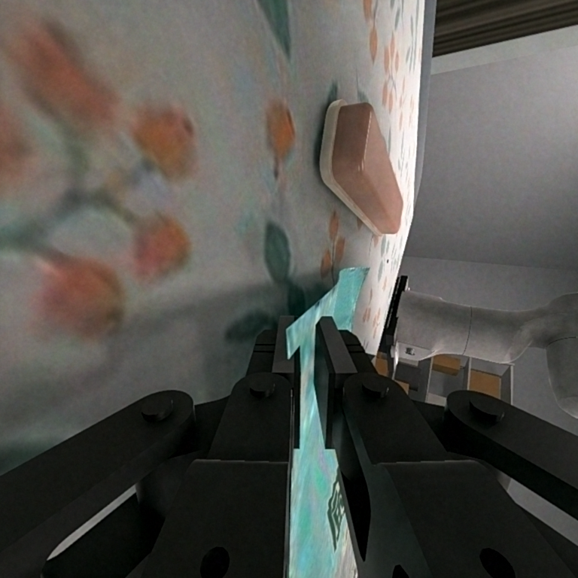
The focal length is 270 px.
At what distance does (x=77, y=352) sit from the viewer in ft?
0.20

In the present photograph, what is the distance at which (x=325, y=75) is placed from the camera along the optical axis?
150mm

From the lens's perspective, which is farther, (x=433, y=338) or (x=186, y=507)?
(x=433, y=338)

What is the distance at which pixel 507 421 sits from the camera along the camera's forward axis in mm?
45

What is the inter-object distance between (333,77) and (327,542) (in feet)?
0.79

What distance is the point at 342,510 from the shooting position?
14.0cm

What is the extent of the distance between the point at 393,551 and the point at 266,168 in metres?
0.12

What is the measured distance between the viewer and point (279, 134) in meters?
0.12

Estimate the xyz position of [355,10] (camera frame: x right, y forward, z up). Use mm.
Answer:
(43, 172, 179)

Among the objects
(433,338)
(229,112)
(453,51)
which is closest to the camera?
(229,112)

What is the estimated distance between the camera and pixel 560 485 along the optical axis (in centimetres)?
3.6

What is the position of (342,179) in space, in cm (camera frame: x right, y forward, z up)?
(3.3, 16.2, 6.6)

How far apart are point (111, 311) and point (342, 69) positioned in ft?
0.63

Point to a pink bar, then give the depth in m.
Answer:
(352,168), 0.152 m

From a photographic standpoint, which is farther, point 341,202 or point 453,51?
point 453,51

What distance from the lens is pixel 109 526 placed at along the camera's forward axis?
0.05 metres

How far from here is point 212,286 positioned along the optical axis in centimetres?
9.8

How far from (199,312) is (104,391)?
0.114 ft
